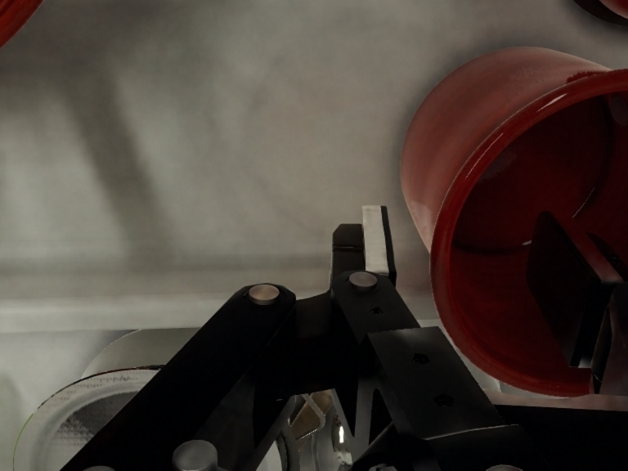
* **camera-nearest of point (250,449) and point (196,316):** Point (250,449)
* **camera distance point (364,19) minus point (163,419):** 12.3 cm
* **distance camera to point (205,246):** 24.4 cm
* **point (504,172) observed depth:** 23.5 cm
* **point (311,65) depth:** 21.9 cm
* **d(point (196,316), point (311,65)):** 9.5 cm
